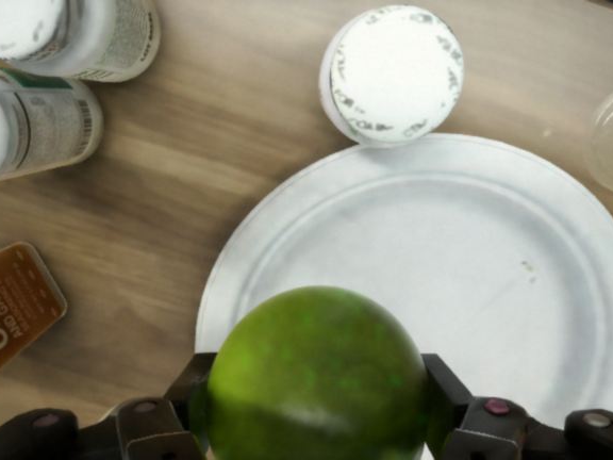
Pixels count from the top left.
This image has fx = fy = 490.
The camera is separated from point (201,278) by 250mm.
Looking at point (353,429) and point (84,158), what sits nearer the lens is point (353,429).
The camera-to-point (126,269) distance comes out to 250mm.
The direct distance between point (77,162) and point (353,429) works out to 188mm.
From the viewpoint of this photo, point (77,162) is 231mm away.
